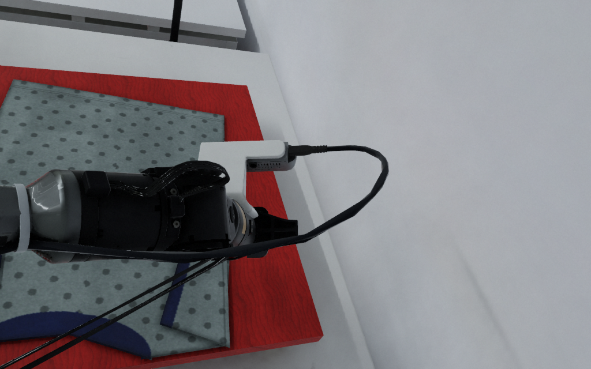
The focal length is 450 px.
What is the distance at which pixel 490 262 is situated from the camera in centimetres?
45.9

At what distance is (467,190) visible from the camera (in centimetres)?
49.0

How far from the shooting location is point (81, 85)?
0.728m

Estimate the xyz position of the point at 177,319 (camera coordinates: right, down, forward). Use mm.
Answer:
(-136, 156, 522)

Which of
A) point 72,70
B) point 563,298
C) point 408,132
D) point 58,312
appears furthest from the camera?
point 72,70

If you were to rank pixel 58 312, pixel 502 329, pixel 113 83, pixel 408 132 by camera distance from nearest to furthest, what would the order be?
pixel 502 329 → pixel 58 312 → pixel 408 132 → pixel 113 83

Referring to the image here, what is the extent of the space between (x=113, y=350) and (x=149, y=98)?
0.422 metres

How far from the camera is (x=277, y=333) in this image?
21.97 inches

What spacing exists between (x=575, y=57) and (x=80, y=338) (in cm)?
47.1

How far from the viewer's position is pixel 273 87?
1.018 metres

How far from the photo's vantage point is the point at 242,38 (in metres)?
1.319

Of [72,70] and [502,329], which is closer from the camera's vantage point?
[502,329]

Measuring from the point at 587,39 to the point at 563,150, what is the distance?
0.091 m

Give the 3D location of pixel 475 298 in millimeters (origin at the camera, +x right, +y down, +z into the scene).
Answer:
(190, 121, 478)

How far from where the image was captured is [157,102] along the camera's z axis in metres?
0.757

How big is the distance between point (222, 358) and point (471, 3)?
52.4 centimetres

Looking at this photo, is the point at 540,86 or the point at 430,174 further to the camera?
the point at 430,174

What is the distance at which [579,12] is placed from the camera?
376mm

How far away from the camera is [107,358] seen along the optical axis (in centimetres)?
48.1

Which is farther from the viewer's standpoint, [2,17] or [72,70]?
[2,17]

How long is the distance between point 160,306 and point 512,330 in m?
0.379

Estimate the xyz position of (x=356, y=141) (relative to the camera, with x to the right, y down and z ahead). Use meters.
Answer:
(0.096, -0.067, 0.708)

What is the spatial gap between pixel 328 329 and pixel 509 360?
0.940 ft
